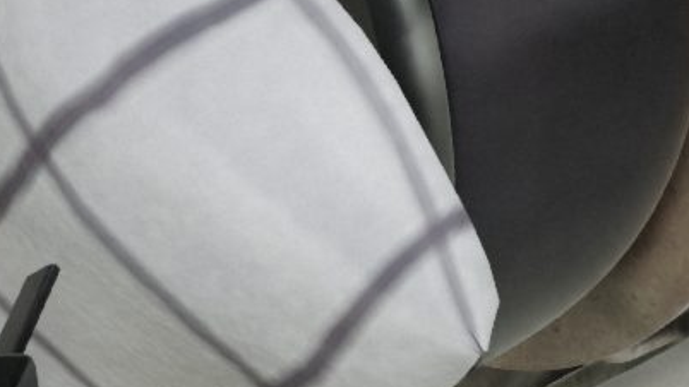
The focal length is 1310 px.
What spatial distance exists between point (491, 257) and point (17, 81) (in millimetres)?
79

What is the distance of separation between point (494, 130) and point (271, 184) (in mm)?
52

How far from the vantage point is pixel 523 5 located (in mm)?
194

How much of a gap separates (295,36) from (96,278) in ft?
0.137

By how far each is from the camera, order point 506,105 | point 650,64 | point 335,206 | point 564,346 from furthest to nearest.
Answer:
point 564,346 → point 650,64 → point 506,105 → point 335,206

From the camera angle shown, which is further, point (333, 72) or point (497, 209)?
point (497, 209)

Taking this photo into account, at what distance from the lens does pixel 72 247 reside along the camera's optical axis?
6.57 inches

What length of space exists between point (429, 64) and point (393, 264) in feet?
0.126

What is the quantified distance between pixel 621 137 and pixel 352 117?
0.081m

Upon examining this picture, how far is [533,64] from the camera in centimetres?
19.6

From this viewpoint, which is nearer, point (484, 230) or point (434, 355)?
point (434, 355)

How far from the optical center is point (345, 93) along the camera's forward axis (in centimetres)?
15.1

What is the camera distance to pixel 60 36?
157 mm

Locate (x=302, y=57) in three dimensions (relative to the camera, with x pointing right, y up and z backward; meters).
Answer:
(-0.005, 0.016, -0.151)

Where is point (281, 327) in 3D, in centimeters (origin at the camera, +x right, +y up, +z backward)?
(-0.7, -1.6, -15.7)

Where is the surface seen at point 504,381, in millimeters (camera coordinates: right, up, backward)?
(48, -57, -394)

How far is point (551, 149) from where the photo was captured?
0.205 m

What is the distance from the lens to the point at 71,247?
0.549 feet

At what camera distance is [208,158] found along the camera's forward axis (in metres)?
0.152

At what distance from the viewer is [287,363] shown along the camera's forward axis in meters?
0.159

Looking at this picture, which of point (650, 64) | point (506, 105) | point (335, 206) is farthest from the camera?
point (650, 64)
